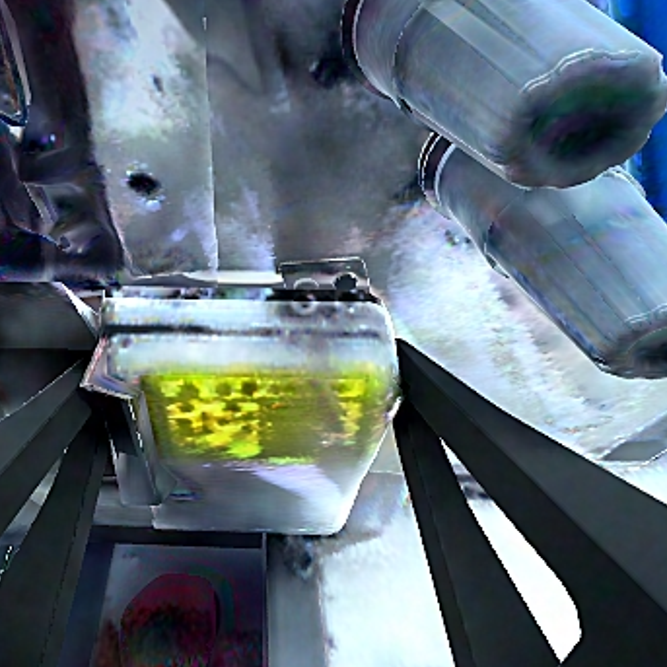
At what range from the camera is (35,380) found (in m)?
0.102

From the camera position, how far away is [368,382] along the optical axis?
10.1 centimetres

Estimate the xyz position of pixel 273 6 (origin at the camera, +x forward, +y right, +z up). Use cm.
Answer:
(6.0, -1.0, 5.6)

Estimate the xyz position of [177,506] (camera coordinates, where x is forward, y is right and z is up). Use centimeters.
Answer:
(15.4, -5.6, -5.1)

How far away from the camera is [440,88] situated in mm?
47

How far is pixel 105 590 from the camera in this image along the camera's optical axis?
10.62 inches

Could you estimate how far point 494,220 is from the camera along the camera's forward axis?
7.3cm

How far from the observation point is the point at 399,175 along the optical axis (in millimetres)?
90

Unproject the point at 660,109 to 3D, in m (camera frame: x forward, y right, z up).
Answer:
(0.042, 0.027, 0.021)

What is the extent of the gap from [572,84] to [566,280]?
3.0 centimetres

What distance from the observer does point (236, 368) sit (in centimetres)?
9.5

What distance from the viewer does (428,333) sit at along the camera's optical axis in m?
0.136

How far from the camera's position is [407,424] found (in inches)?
4.44

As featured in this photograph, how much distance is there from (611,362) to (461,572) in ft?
0.182
